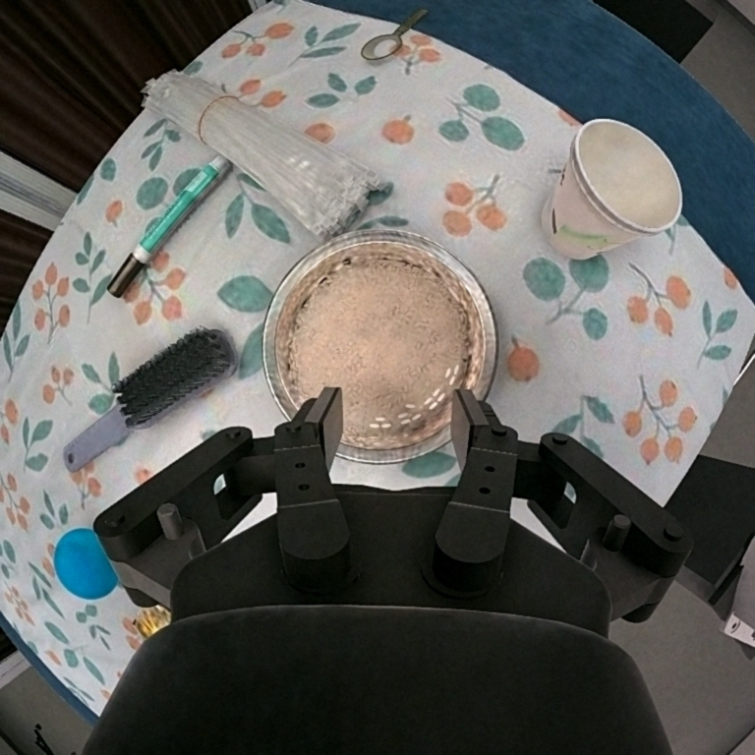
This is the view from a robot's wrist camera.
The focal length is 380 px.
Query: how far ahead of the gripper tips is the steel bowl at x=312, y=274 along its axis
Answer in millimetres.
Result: 78 millimetres
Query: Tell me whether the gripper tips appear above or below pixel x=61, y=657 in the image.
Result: Above
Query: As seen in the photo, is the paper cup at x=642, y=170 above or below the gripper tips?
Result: Above
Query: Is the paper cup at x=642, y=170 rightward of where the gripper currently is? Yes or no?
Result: Yes
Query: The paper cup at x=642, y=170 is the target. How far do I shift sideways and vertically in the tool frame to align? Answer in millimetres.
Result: 154 millimetres to the right; 131 millimetres up
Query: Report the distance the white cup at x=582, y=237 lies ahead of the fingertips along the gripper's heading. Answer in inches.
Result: 3.1 inches
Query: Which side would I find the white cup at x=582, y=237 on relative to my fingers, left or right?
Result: Right
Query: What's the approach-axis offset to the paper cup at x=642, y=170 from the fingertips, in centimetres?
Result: 7.1 centimetres
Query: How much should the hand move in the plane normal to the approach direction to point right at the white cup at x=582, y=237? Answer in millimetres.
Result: 113 millimetres to the right; 81 millimetres up
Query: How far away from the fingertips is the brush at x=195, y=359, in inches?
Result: 5.7 inches
